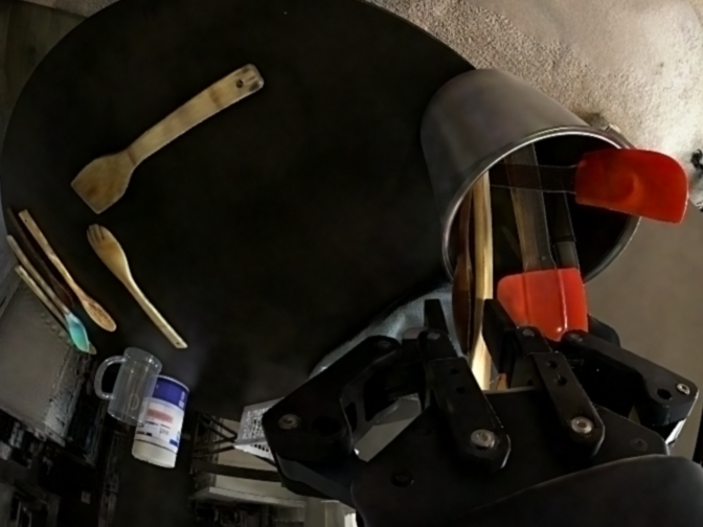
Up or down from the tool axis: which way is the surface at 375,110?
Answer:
For pointing at the surface at 375,110, the required vertical shift in the gripper frame is up.
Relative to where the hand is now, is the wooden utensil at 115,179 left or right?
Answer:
Confirmed: left.
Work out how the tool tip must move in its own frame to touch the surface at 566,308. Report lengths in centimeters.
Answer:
In the end effector's own frame, reaching the surface at 566,308 takes a move of 8.3 centimeters to the right, 1.7 centimeters down and 4.2 centimeters forward.
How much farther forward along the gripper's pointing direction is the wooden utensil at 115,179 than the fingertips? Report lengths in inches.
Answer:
Looks like 5.7 inches.
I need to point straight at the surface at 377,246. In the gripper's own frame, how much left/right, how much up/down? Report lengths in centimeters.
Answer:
Shift 6.0 centimeters to the left and 2.3 centimeters down.
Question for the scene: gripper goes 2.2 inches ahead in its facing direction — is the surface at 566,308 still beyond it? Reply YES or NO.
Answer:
NO.
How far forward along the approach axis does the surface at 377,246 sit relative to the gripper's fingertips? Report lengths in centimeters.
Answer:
Still 24.3 centimeters.
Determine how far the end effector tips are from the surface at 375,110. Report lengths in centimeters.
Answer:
Roughly 21.1 centimeters.
